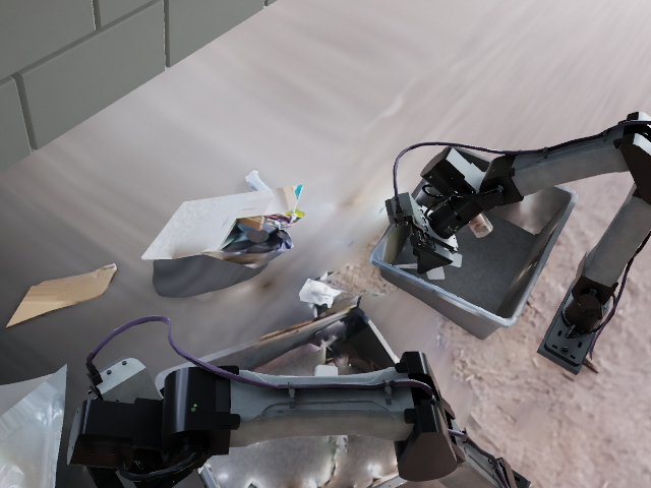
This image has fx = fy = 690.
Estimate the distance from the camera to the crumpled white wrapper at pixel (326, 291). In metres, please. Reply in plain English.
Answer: Looks like 1.27 m.
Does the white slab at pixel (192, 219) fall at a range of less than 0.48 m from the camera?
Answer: No.
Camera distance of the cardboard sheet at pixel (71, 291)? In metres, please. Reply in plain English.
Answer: Somewhere near 1.21 m.
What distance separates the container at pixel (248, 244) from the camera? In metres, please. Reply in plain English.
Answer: Somewhere near 1.20 m.
